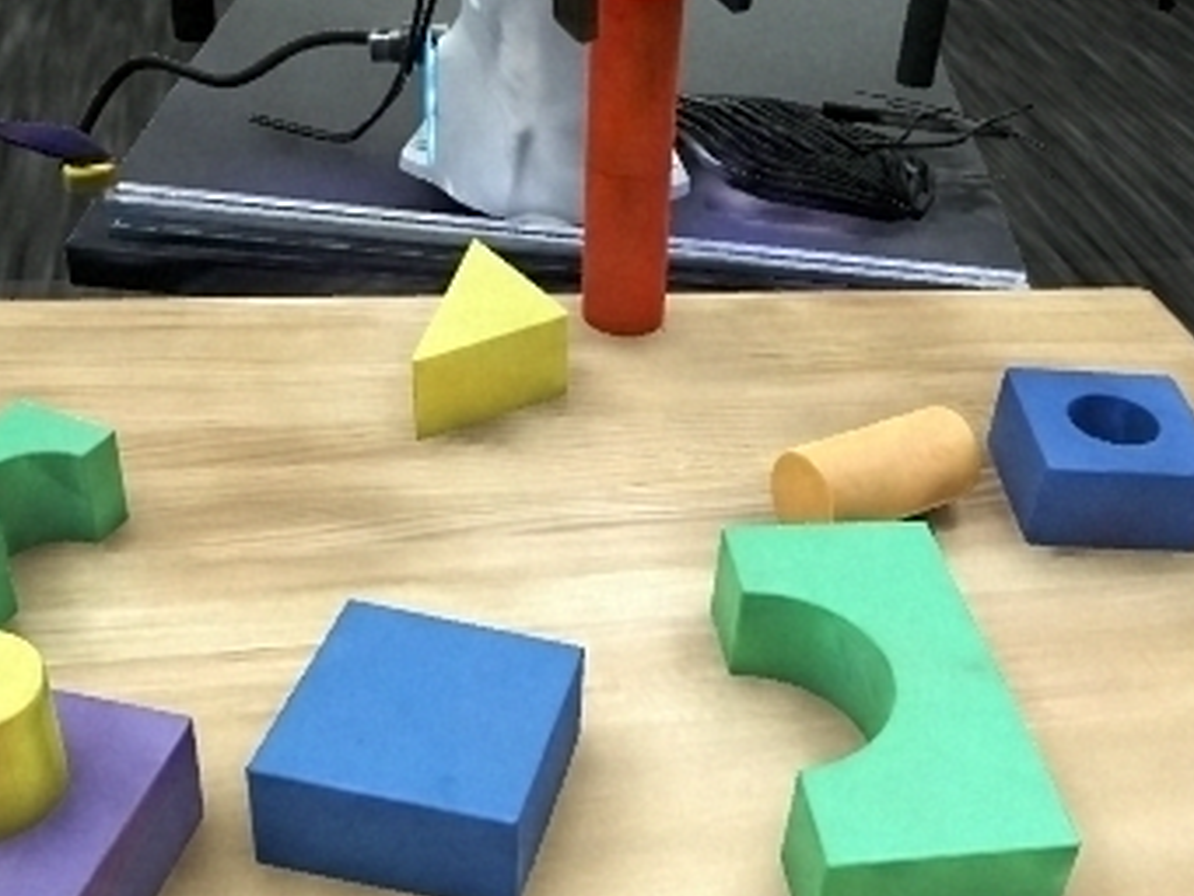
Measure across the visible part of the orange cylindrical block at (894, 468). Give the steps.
True size ~ 8.3 cm
Endpoints: (774, 506), (976, 444)
Apparent size = sqrt((976 - 774)**2 + (506 - 444)**2) = 211 px
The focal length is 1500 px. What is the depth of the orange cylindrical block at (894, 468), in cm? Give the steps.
Depth = focal length * true size / apparent size = 1500 * 8.3 / 211 = 59.0 cm
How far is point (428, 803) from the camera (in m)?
0.397
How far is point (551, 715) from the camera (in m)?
0.429
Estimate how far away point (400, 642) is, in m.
0.444
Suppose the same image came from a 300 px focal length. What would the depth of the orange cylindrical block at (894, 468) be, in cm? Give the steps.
Depth = focal length * true size / apparent size = 300 * 8.3 / 211 = 11.8 cm
